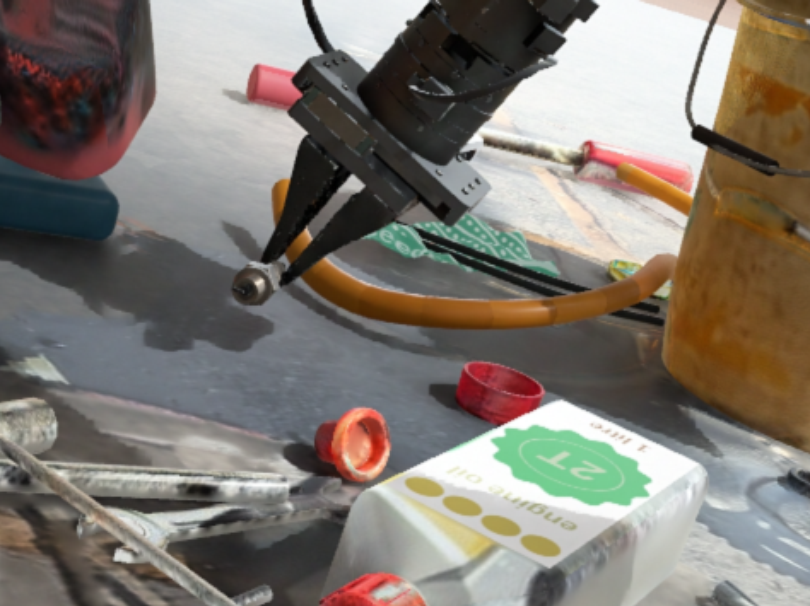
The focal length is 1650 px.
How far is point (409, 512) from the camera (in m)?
0.558
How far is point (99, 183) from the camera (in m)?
0.924
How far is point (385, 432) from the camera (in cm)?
71.7
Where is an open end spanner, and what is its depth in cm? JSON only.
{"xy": [238, 519], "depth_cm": 63.2}
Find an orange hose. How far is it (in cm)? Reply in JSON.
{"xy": [559, 313], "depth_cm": 89.4}
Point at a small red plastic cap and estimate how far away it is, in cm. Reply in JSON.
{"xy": [369, 437], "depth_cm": 72.0}
